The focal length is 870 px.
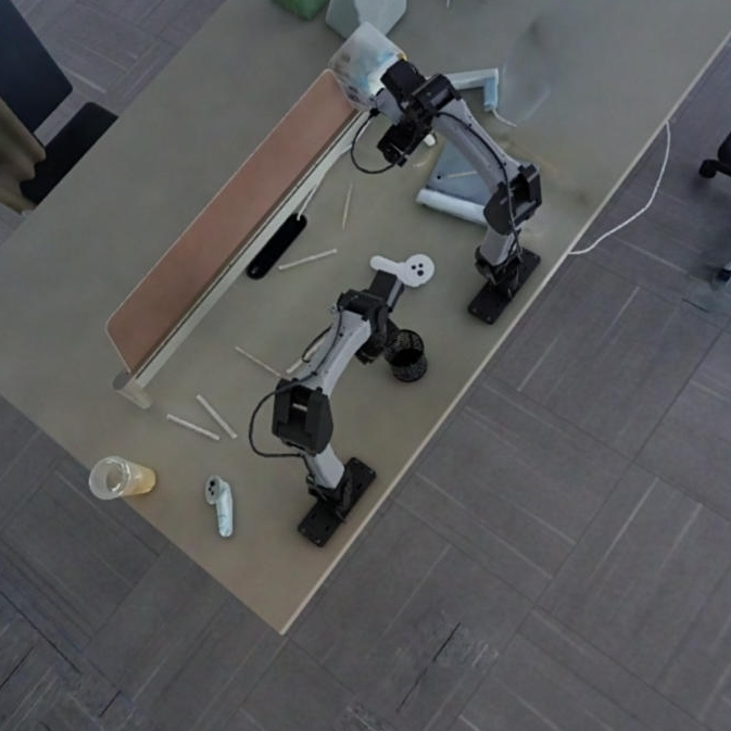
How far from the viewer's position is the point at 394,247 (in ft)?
6.834

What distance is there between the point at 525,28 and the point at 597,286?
86.5 centimetres

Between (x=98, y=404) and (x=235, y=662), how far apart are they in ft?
3.061

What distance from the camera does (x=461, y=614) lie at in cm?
245.9

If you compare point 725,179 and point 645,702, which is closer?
point 645,702

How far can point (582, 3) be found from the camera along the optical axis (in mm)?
2264

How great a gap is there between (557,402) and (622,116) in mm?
894

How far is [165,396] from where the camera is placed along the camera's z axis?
6.690 ft

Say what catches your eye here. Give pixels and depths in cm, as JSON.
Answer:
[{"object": "reddish-brown desk divider", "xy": [155, 328], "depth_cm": 191.2}]

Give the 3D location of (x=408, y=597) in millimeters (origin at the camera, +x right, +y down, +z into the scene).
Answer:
(124, 669, 2502)

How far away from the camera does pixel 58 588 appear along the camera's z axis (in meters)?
2.709

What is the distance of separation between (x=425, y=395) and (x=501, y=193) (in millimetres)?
541

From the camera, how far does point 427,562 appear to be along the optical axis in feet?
8.308

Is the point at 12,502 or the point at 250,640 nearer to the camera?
the point at 250,640

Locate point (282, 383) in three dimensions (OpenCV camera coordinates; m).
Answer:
(-0.141, 0.032, 1.478)

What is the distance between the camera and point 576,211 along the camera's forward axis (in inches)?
79.92

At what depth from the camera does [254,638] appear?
2.537 m

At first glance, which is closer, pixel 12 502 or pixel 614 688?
pixel 614 688
